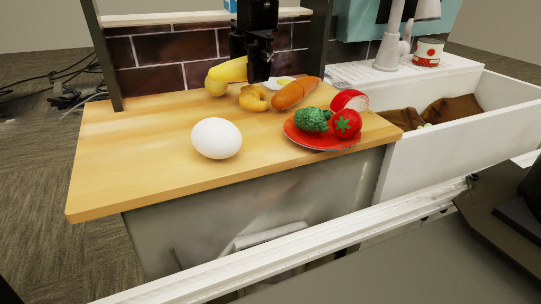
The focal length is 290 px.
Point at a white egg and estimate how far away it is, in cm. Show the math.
Position in the image: (207, 136)
Endpoints: (191, 138), (241, 138)
Span in pixels = 241 - 191 = 50 px
Physical span ≈ 5.3 cm
Distance = focal length * physical span / span in pixels = 290 * 5.3 / 50 = 30.7 cm
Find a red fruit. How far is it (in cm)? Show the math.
Position in the image: (343, 122)
Endpoints: (331, 123), (362, 123)
Span in pixels = 362 - 331 = 31 px
Physical span ≈ 3.4 cm
Distance = focal length * physical span / span in pixels = 290 * 3.4 / 31 = 31.8 cm
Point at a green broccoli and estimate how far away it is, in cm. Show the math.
Position in the image: (318, 120)
Endpoints: (309, 131), (314, 107)
Span in pixels = sqrt((314 - 309)^2 + (131 - 107)^2) = 25 px
Physical span ≈ 2.9 cm
Distance = focal length * physical span / span in pixels = 290 * 2.9 / 25 = 33.6 cm
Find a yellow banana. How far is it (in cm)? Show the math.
Position in the image: (233, 69)
Endpoints: (208, 72), (246, 68)
Span in pixels = sqrt((246 - 208)^2 + (72 - 68)^2) = 38 px
Physical span ≈ 5.1 cm
Distance = focal length * physical span / span in pixels = 290 * 5.1 / 38 = 38.9 cm
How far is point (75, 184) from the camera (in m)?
0.28
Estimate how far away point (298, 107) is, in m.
0.43
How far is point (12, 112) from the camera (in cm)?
160.9
